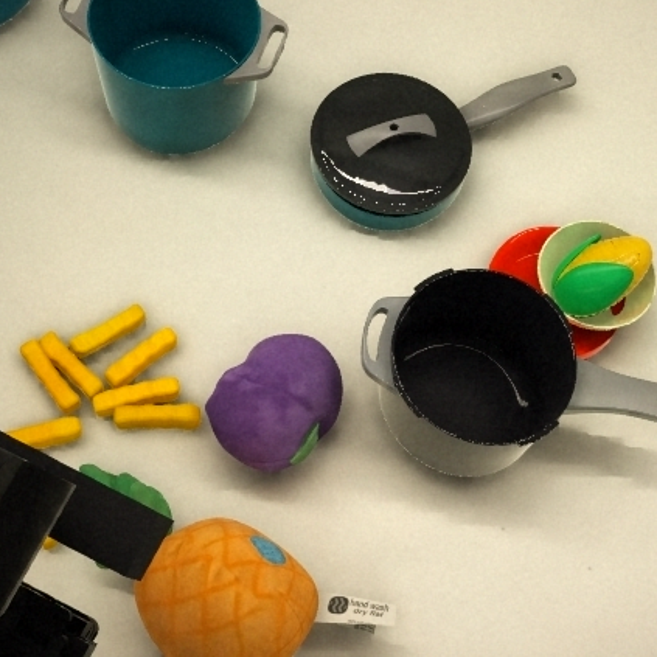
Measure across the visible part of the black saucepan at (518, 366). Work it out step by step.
Actual size ≈ 11.0 cm
Edges: (493, 270), (538, 439)
Size in pixels = √((538 − 493)² + (439 − 270)²) = 175 px
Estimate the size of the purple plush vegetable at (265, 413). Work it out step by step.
Actual size ≈ 8.5 cm
Edges: (228, 451), (329, 351)
Size in pixels = √((329 − 228)² + (451 − 351)²) = 142 px
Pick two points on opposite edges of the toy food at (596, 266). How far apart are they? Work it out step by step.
Actual size ≈ 4.5 cm
Edges: (580, 244), (622, 299)
Size in pixels = √((622 − 580)² + (299 − 244)²) = 69 px
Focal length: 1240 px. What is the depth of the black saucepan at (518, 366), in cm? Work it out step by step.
Depth = focal length × actual size / size in pixels = 1240 × 11.0 / 175 = 77.9 cm
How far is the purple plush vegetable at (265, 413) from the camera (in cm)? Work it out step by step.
Depth = focal length × actual size / size in pixels = 1240 × 8.5 / 142 = 74.2 cm
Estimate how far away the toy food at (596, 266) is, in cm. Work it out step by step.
Depth = focal length × actual size / size in pixels = 1240 × 4.5 / 69 = 80.9 cm
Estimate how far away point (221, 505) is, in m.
0.756
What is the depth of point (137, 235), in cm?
83.1
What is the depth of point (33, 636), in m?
0.471
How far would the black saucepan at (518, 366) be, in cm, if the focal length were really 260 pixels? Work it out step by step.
Depth = focal length × actual size / size in pixels = 260 × 11.0 / 175 = 16.3 cm
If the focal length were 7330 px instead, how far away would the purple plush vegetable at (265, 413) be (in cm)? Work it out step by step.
Depth = focal length × actual size / size in pixels = 7330 × 8.5 / 142 = 438.8 cm
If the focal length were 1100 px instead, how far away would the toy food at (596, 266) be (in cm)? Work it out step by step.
Depth = focal length × actual size / size in pixels = 1100 × 4.5 / 69 = 71.7 cm
